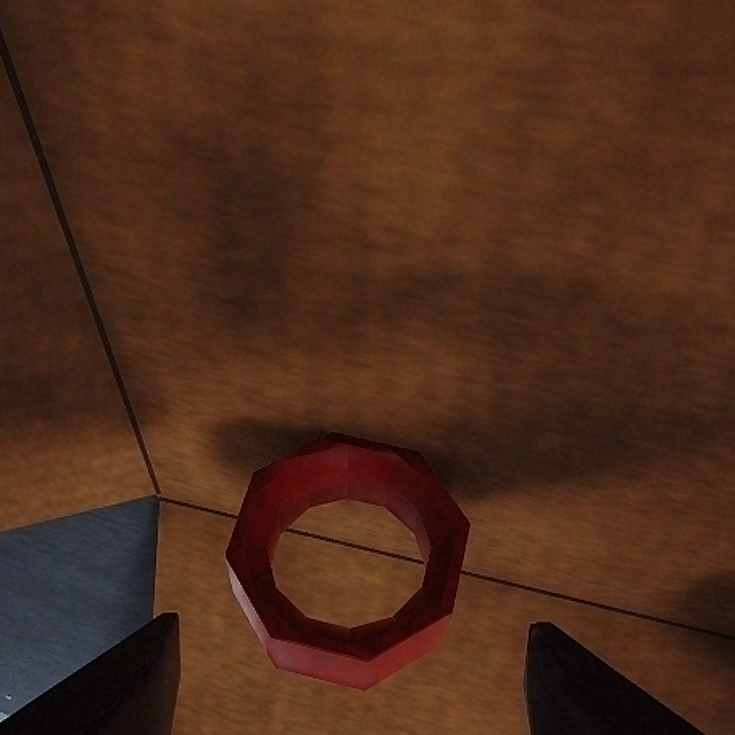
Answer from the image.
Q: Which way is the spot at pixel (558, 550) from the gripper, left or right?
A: right
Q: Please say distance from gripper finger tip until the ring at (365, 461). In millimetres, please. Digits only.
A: 28
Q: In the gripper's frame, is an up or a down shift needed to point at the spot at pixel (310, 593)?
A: down
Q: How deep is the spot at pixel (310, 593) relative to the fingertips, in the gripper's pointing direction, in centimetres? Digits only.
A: 5.3
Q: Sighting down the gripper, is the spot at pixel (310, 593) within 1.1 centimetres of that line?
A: No.
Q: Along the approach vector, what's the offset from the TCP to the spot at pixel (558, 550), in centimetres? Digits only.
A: 3.1
